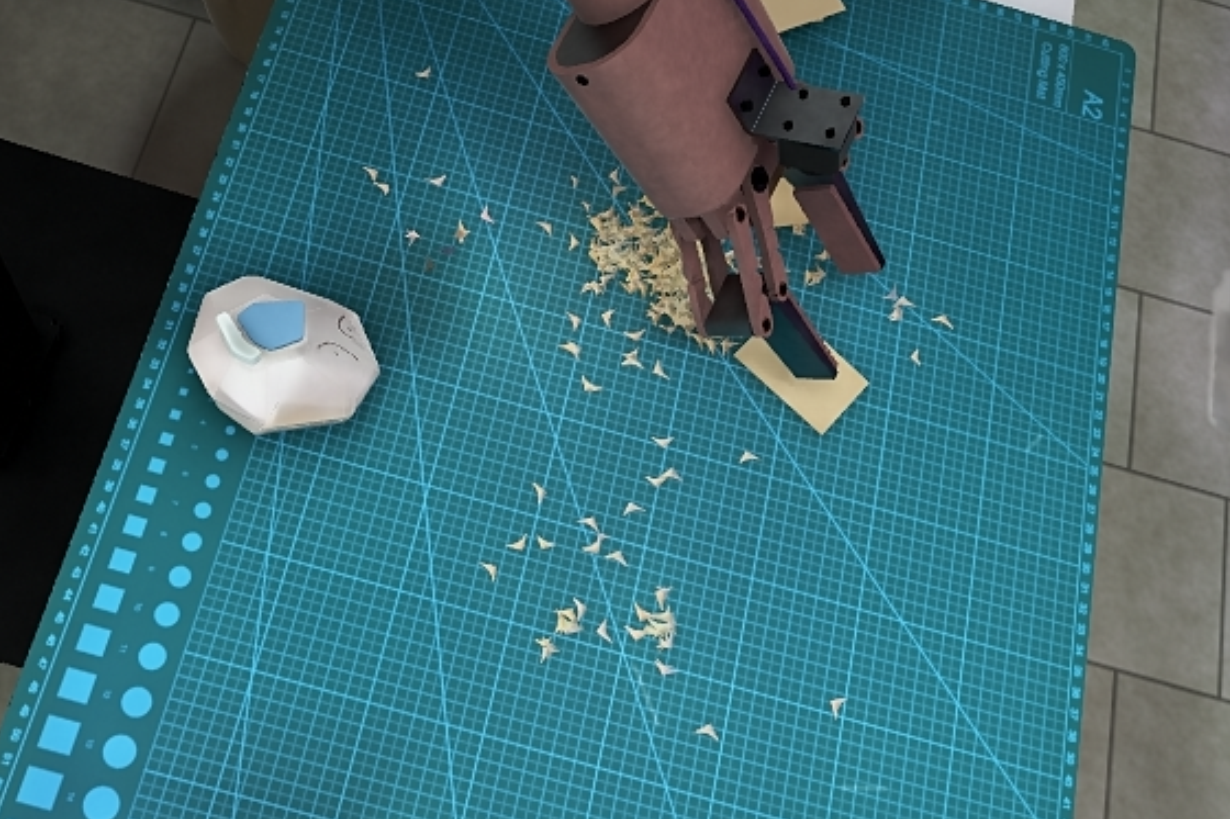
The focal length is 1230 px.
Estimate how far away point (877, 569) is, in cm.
56.6
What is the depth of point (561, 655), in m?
0.537
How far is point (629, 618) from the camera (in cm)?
54.6
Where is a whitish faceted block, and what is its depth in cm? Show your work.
Pixel: (308, 367)
Endpoints: (192, 333), (368, 392)
Span in the image = √((368 − 192)² + (392 − 333)²) = 186 px
Physical span ≈ 8.1 cm
Distance from the camera = focal length × physical span / span in the image = 1230 × 8.1 / 186 = 53.6 cm
